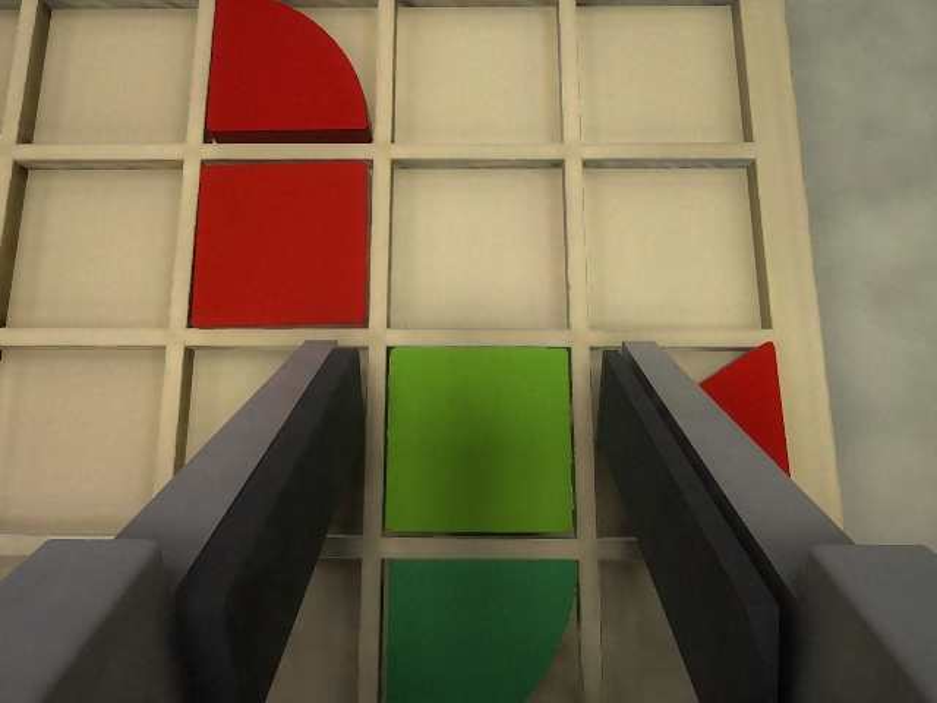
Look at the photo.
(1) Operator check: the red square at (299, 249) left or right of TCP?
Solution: Left.
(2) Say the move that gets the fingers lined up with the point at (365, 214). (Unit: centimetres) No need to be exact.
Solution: Left: 2 cm, then up: 2 cm.
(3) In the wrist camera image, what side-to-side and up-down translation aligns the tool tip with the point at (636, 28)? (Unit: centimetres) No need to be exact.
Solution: Right: 3 cm, then up: 5 cm.
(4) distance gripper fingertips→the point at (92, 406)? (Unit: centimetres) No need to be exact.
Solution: Approx. 6 cm.
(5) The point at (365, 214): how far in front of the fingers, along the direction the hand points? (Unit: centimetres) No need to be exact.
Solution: Approx. 2 cm.
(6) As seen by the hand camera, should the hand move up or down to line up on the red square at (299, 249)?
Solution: Up.
